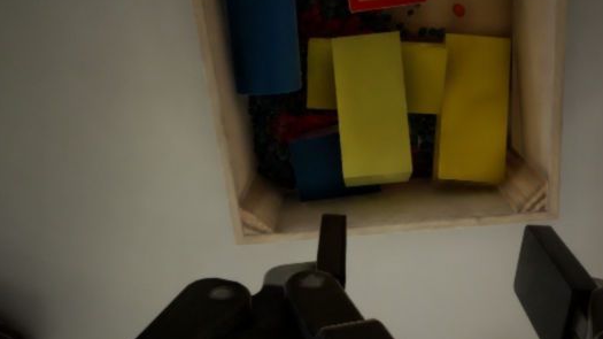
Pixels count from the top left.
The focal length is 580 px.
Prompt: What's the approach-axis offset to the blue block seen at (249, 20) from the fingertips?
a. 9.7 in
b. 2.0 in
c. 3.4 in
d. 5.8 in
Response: c

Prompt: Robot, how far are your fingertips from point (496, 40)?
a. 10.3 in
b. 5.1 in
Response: b

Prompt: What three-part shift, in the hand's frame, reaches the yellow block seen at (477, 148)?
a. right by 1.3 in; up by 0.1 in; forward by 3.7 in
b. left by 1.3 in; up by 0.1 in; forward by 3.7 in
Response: a

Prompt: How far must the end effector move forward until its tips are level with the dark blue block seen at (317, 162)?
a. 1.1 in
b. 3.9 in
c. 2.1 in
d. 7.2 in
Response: b

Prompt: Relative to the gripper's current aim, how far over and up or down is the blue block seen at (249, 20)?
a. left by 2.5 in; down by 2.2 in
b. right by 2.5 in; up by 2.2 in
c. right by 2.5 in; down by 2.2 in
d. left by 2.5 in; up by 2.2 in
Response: d

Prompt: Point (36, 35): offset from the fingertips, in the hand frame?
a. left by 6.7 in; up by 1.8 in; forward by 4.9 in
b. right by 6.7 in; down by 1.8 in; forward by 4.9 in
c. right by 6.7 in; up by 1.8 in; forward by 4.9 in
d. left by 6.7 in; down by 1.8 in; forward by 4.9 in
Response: a

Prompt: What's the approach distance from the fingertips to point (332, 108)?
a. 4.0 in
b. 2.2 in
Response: a

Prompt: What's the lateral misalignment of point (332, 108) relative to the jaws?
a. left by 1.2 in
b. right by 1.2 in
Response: a

